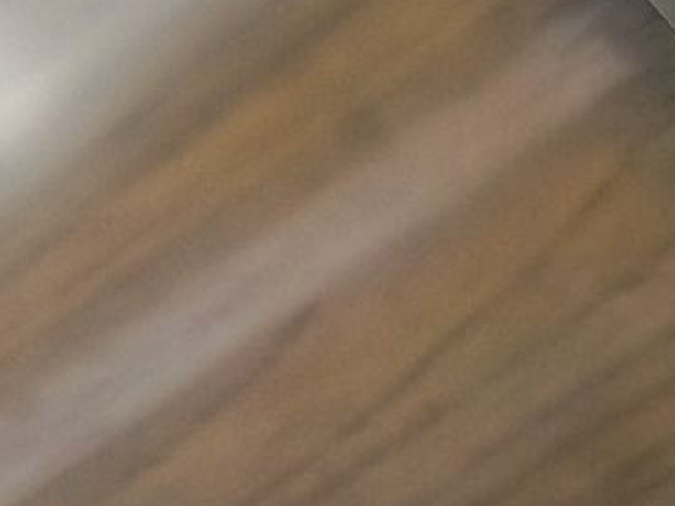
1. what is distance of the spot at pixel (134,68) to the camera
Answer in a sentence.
Seen from the camera, the spot at pixel (134,68) lies at a depth of 228 millimeters.
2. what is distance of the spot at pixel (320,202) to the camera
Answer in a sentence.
Seen from the camera, the spot at pixel (320,202) lies at a depth of 237 millimeters.
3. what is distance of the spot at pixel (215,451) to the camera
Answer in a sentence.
Seen from the camera, the spot at pixel (215,451) lies at a depth of 260 millimeters.
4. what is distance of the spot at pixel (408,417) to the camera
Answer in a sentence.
Seen from the camera, the spot at pixel (408,417) lies at a depth of 254 millimeters.
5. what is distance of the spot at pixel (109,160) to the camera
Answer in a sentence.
Seen from the camera, the spot at pixel (109,160) lies at a depth of 235 millimeters.
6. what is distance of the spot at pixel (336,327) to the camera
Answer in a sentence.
Seen from the camera, the spot at pixel (336,327) lies at a depth of 247 millimeters.
